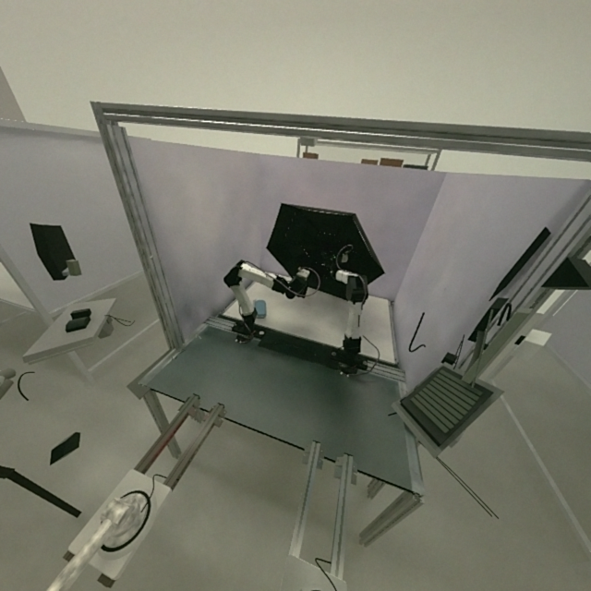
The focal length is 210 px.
The real-world distance between the slatted square panel at (440, 409) and point (324, 184) is approximately 143 cm.
Going straight from point (548, 203) to the dark block at (80, 323) covers 139 cm.
distance from point (174, 196) to point (379, 227) is roughly 128 cm
From the viewpoint of this photo, the dark block at (80, 323) is 70 cm away.
From the viewpoint of this photo, the slatted square panel at (440, 409) is 55 cm away.
Between point (319, 229) and point (174, 196), the greater distance from the camera belongs to point (319, 229).
